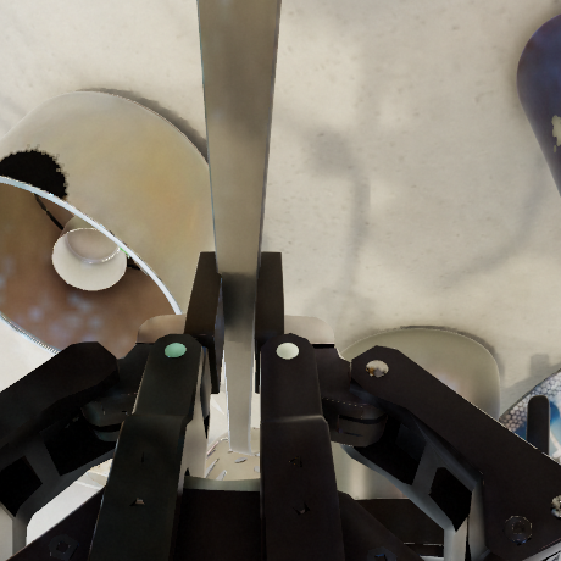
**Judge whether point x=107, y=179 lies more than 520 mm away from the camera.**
No.

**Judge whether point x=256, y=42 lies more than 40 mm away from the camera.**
Yes.

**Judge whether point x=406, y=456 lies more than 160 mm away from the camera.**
No.

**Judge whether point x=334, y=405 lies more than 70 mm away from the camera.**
Yes.

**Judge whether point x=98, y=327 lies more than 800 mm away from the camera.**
No.

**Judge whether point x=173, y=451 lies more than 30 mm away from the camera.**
Yes.

